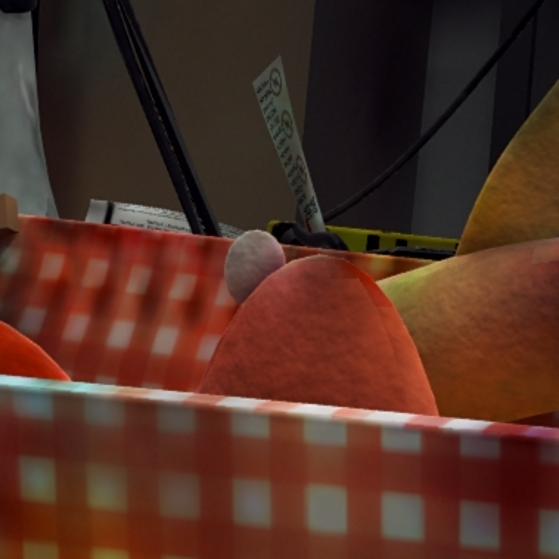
Guess how far the point at (x=261, y=250) is from the lens. In mm, please. Reply in plain English. -> The distance between the lens and the point at (x=261, y=250) is 518 mm.
I need to know: is the point at (x=550, y=146) over 1000 mm from the camera? Answer yes or no. -> No.
Tell me how far it is between the point at (x=362, y=195) and the point at (x=276, y=515). In mm, please. Reply in plain English. -> The 3D distance between the point at (x=362, y=195) and the point at (x=276, y=515) comes to 1303 mm.
Relative to the camera, is the point at (x=276, y=515) farther off than the point at (x=46, y=208)? Answer yes or no. -> No.
Which is farther from the spot the photo was taken from, the point at (x=185, y=220) or the point at (x=362, y=195)? Reply in plain English. -> Of the two, the point at (x=185, y=220) and the point at (x=362, y=195), the farther is the point at (x=362, y=195).
Report the depth value at the point at (x=223, y=558). In mm, please. Reply in plain English. -> Seen from the camera, the point at (x=223, y=558) lies at a depth of 462 mm.
How far off is the point at (x=185, y=220) from the point at (x=223, y=558) in mm? Reply in plain English. -> The Euclidean distance from the point at (x=223, y=558) to the point at (x=185, y=220) measures 1039 mm.
